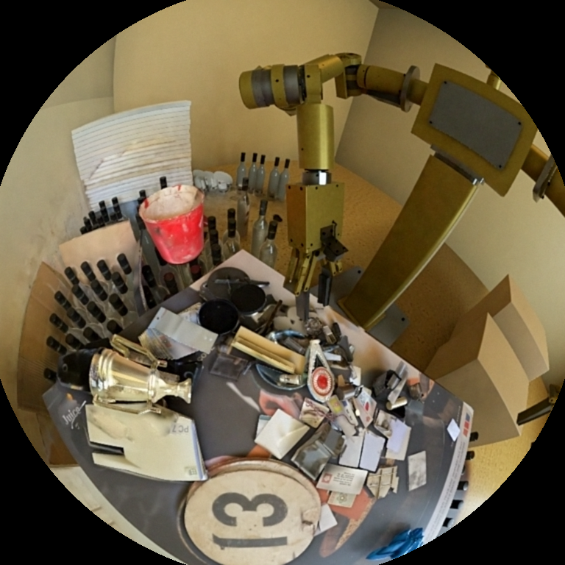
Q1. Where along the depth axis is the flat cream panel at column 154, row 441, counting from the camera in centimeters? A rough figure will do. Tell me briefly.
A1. Looks like 18 cm.

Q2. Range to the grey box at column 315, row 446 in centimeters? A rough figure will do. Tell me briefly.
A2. Estimated at 25 cm.

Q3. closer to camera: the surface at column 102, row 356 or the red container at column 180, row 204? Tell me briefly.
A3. The surface at column 102, row 356, I think.

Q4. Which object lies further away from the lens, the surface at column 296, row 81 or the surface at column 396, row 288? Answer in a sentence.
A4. I'd go with the surface at column 396, row 288.

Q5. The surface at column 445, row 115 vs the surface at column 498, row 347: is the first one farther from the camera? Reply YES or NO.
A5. NO

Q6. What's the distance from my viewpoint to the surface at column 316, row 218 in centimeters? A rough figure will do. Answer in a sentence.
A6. It's roughly 27 cm from the lens.

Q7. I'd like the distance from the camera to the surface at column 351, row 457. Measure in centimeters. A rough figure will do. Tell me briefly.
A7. Roughly 26 cm.

